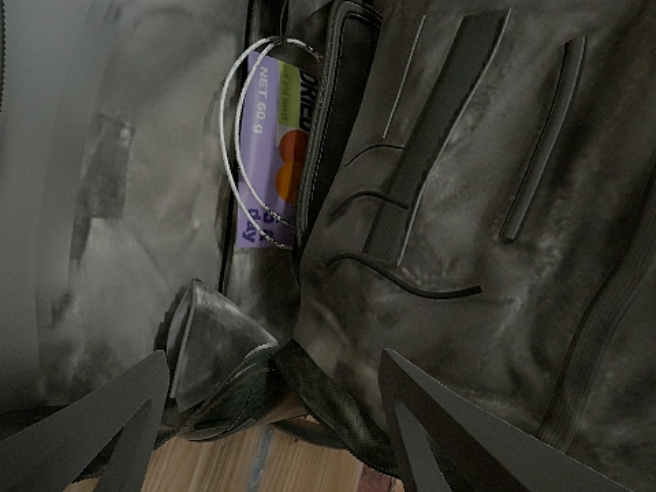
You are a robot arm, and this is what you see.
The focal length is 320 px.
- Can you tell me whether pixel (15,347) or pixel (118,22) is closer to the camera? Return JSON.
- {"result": "pixel (15,347)"}
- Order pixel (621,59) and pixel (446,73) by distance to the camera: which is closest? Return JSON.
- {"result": "pixel (621,59)"}
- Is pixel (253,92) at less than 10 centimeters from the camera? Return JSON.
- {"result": false}
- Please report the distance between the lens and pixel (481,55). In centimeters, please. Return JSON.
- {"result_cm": 16.3}
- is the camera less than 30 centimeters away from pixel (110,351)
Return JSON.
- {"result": true}
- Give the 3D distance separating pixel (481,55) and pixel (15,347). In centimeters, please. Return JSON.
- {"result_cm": 27.3}
